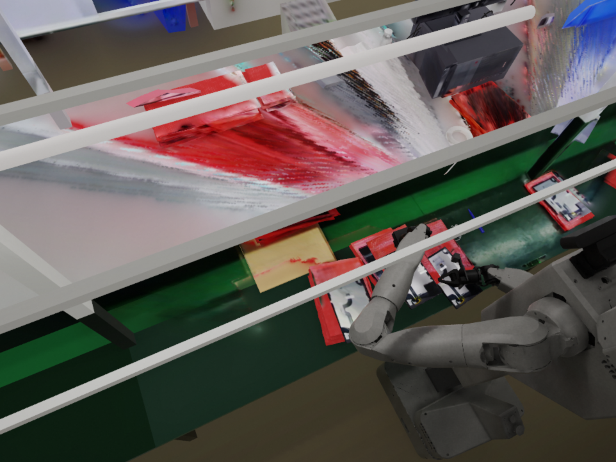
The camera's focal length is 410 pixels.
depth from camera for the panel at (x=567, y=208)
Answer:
About 2.0 metres
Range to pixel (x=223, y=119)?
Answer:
About 1.5 metres
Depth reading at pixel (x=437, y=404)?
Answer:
About 1.9 metres
